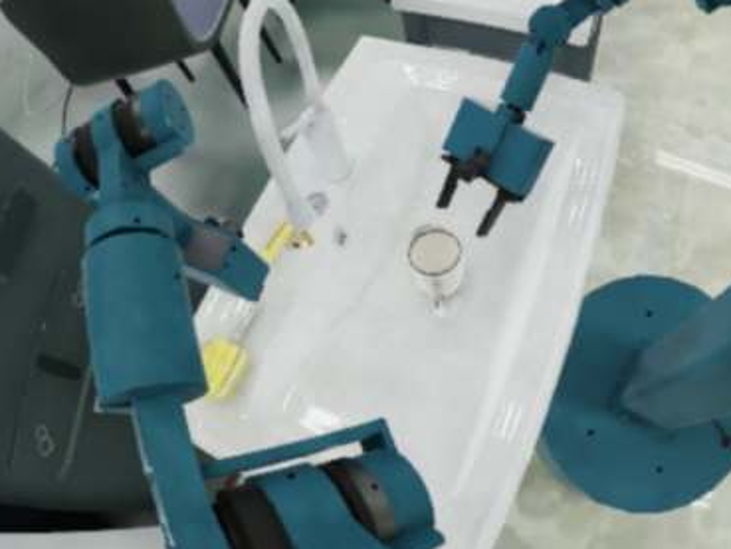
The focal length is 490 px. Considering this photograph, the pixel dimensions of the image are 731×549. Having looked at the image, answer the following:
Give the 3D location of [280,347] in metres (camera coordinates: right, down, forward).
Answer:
(-0.116, 0.100, 0.652)

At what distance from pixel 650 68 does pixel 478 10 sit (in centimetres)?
123.0

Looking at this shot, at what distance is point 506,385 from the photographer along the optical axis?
560 mm

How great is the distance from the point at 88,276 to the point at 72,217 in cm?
46.4

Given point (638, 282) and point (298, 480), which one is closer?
point (298, 480)

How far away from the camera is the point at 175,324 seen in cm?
25.8

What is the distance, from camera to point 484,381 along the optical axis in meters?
0.65

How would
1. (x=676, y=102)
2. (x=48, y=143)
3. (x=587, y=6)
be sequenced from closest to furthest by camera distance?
(x=587, y=6) < (x=676, y=102) < (x=48, y=143)

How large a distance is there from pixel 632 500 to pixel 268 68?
1.63 meters

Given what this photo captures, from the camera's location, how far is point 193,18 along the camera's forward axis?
109.7 centimetres

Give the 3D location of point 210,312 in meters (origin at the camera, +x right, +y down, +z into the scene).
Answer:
(-0.212, 0.053, 0.645)

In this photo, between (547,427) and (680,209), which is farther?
(680,209)

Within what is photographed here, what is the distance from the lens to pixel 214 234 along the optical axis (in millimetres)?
454

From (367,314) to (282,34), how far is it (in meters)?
1.27

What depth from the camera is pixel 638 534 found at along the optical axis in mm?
1041

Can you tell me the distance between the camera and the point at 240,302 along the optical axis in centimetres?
66.1

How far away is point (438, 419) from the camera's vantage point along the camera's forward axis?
0.63 meters

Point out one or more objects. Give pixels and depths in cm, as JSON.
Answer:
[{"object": "white cup", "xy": [438, 266], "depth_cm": 78.0}, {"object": "white tap", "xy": [323, 151], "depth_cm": 64.4}, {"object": "yellow bottle brush", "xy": [232, 359], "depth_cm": 59.5}]
